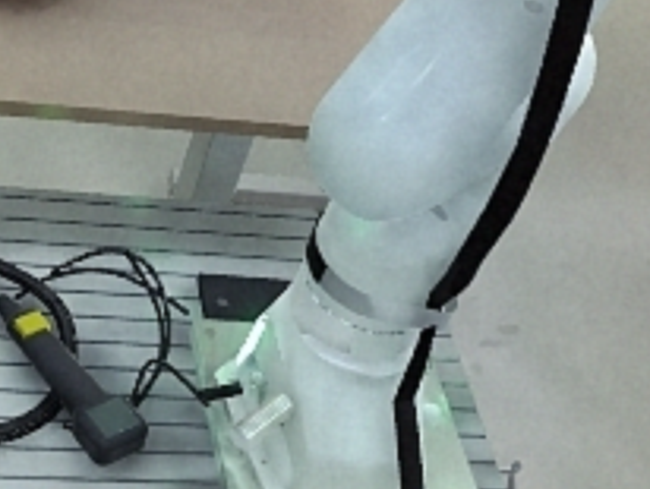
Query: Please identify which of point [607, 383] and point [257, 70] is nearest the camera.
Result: Point [257, 70].
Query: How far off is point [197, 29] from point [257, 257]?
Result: 0.22 m.
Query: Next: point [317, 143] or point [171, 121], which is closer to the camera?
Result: Point [317, 143].
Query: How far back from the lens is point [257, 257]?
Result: 1.47 m.
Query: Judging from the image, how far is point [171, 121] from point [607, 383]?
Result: 1.43 m.
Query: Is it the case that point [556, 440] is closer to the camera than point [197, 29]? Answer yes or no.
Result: No.
